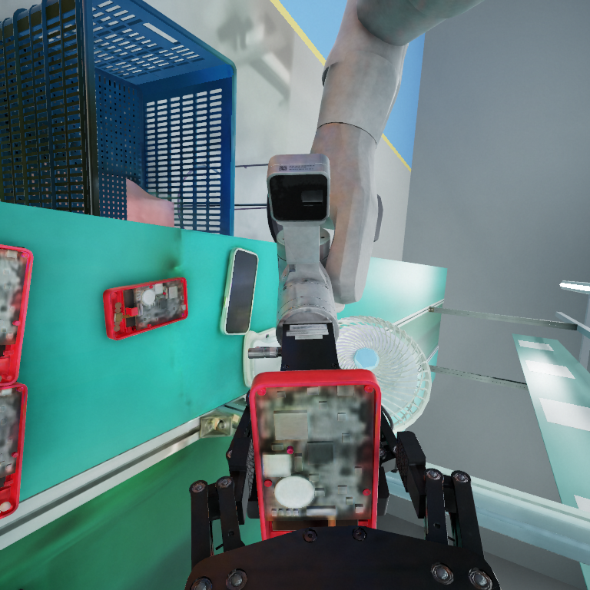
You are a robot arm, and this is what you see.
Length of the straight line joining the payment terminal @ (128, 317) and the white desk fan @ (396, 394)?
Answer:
The payment terminal @ (128, 317) and the white desk fan @ (396, 394) are 15.7 in apart.
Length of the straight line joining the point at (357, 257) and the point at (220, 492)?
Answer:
The point at (357, 257) and the point at (220, 492) are 11.0 in apart.
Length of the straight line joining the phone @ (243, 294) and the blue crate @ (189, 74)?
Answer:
The phone @ (243, 294) and the blue crate @ (189, 74) are 34.4 in apart.
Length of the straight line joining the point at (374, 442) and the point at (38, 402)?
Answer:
The point at (374, 442) and the point at (38, 402) are 14.7 in apart.
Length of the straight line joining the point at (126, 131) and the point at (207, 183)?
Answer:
The point at (126, 131) and the point at (207, 183) are 13.7 in apart.
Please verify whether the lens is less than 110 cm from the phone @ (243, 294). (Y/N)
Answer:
Y.
